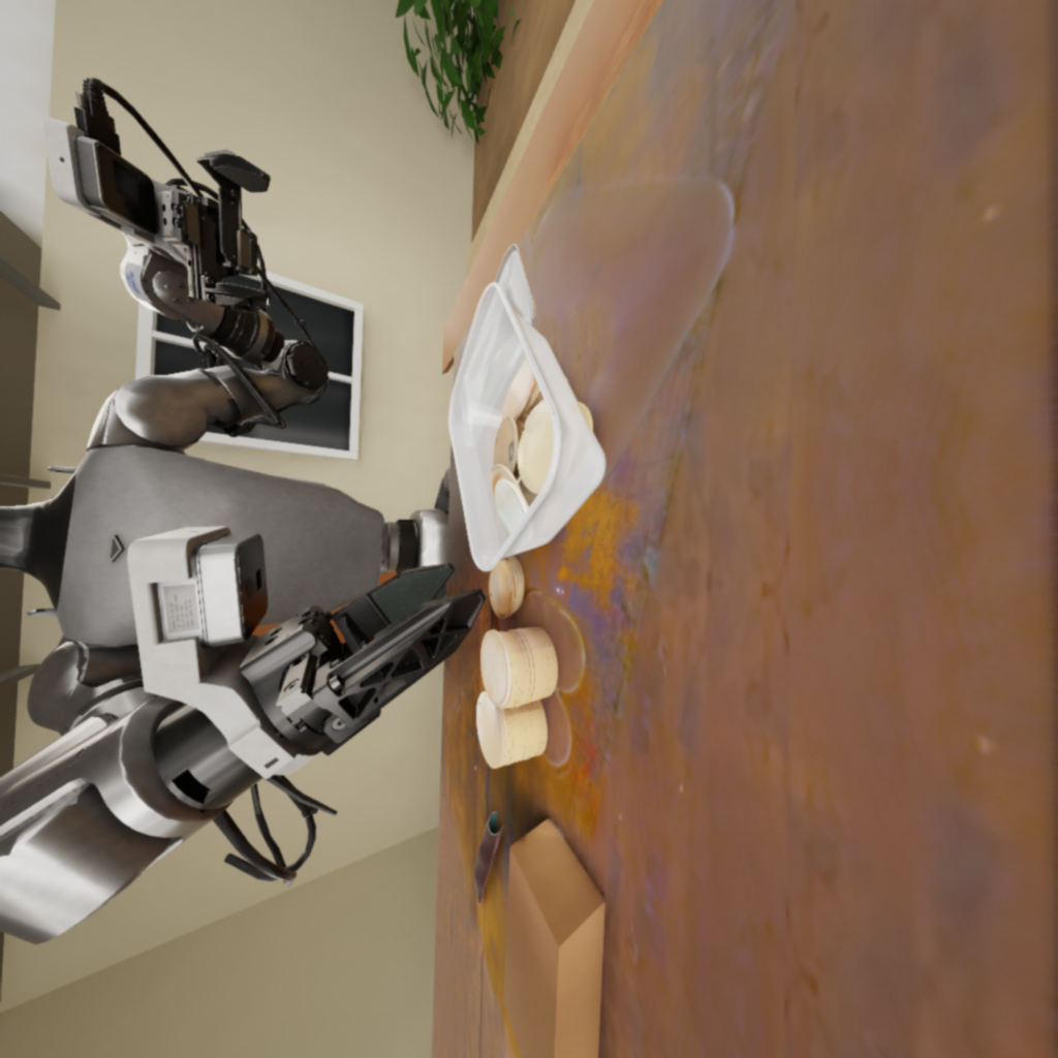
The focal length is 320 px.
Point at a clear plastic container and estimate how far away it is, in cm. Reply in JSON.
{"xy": [586, 460], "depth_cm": 16.1}
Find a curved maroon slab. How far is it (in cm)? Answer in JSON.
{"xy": [489, 834], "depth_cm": 28.2}
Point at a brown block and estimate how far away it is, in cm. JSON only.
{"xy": [561, 892], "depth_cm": 17.6}
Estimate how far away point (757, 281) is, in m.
0.115
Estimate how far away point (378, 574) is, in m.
0.480
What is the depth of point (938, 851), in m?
0.076
